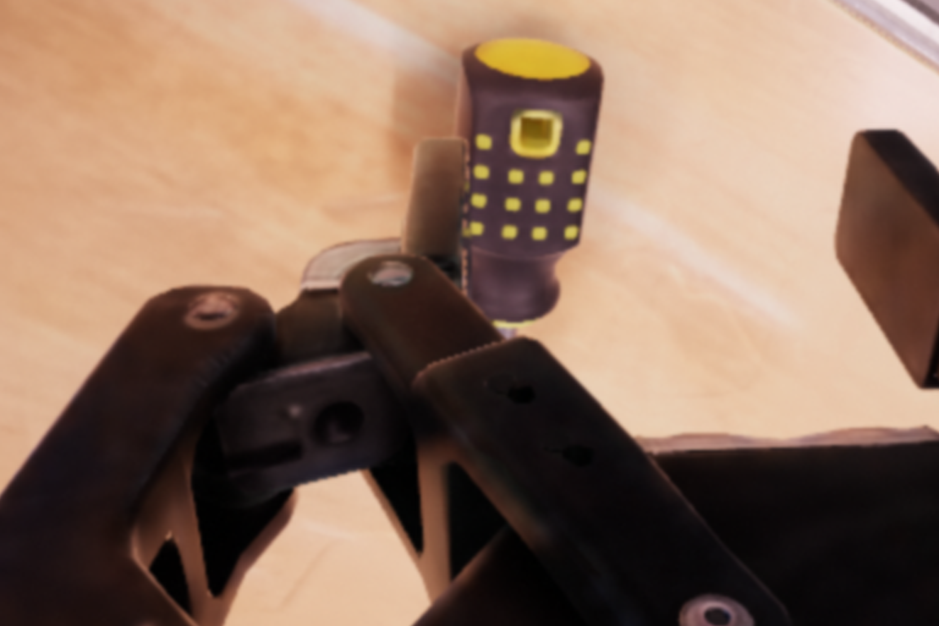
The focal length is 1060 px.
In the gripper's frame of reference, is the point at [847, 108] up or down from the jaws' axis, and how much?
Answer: Down by 0.018 m
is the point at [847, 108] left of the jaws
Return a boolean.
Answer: False
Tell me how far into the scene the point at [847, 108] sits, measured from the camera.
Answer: Approximately 0.242 m
